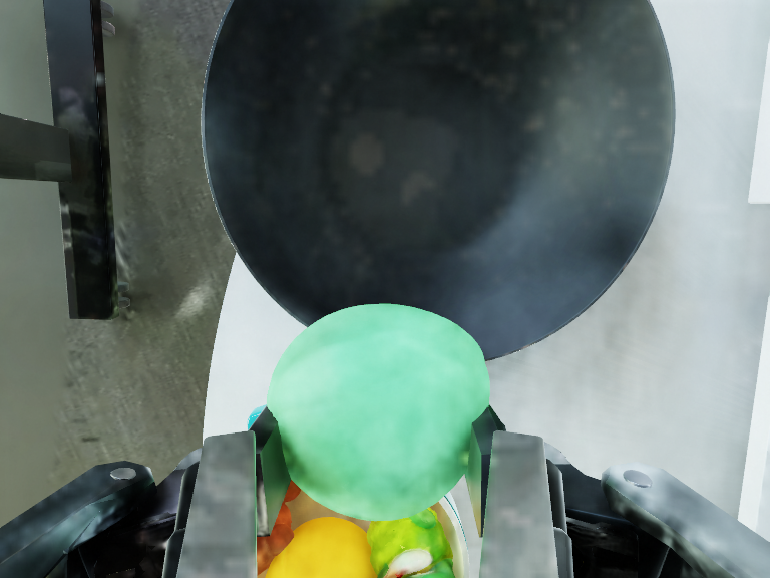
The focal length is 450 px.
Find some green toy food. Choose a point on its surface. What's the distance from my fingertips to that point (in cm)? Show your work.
Where the fingertips would meet: pixel (378, 414), depth ≈ 13.9 cm
Green toy food: pixel (371, 407), depth ≈ 10.3 cm
Ahead = object depth − fingertip depth = 10.3 − 13.9 = -3.6 cm
Right of the fingertips ≈ -0.1 cm
Down from the fingertips ≈ -1.2 cm
Straight-line distance = √(ahead² + right² + down²) = √((-3.6)² + (-0.1)² + (-1.2)²) = 3.8 cm
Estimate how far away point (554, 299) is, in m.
0.188
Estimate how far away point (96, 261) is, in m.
0.847
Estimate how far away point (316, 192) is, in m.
0.217
